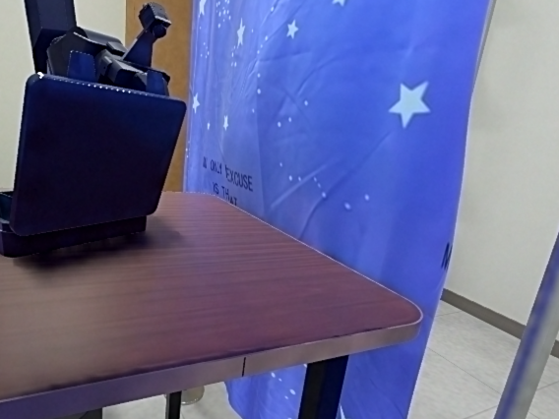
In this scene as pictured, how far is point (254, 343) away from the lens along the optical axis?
10.74 inches

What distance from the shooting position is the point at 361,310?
0.359 meters

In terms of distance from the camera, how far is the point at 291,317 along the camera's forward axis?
12.74 inches

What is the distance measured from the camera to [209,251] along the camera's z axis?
464 mm

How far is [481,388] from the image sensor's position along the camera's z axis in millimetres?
1544

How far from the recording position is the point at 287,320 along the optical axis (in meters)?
0.317

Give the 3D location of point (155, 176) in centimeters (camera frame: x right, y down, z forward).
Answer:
(-16.2, -3.6, 46.9)

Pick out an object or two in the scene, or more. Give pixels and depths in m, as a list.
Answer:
- black parts bin (113, 161): 0.403 m

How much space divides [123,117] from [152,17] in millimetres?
146

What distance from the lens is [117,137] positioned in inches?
15.46

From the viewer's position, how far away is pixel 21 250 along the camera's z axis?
362 millimetres

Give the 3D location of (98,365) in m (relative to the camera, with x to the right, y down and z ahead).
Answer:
(-0.116, 0.100, 0.220)

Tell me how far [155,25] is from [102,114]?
160 mm
